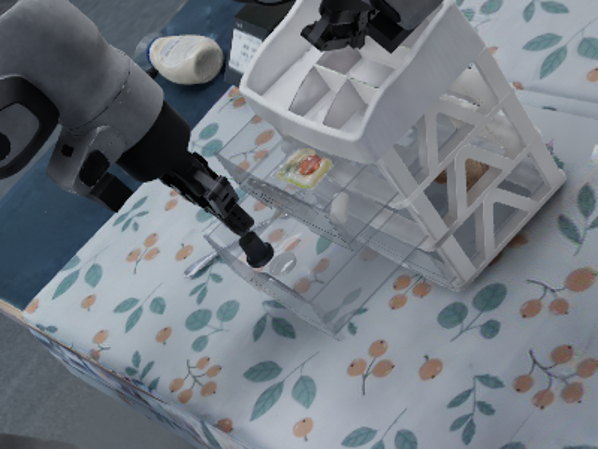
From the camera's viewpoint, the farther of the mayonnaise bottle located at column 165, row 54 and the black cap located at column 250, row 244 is the mayonnaise bottle.
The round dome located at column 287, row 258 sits 1.4 m from the camera.
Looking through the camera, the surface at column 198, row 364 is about 1.4 m away.
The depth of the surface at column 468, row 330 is 1.3 m.
